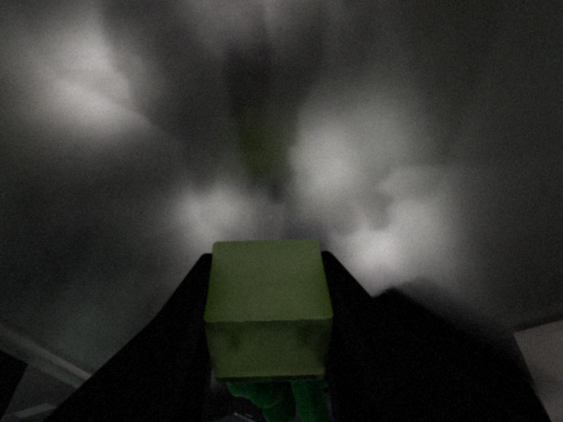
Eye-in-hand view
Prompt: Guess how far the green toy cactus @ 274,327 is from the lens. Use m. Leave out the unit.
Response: 0.089

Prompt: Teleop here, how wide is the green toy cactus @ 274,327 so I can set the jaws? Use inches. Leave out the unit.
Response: 1.2

